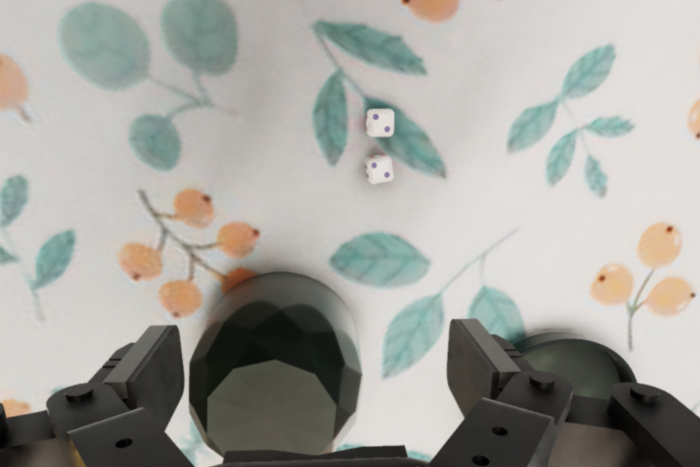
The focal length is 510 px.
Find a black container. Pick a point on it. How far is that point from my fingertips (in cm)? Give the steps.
Where the fingertips would meet: pixel (316, 347), depth ≈ 15.4 cm
Black container: pixel (295, 371), depth ≈ 18.5 cm
Forward = object depth - fingertip depth = 18.5 - 15.4 = 3.1 cm
Right of the fingertips ≈ -0.9 cm
Down from the fingertips ≈ 1.2 cm
Total distance = √(forward² + right² + down²) = √(3.1² + (-0.9)² + 1.2²) = 3.4 cm
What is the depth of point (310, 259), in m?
0.24
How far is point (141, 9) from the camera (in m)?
0.20
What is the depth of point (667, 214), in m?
0.24
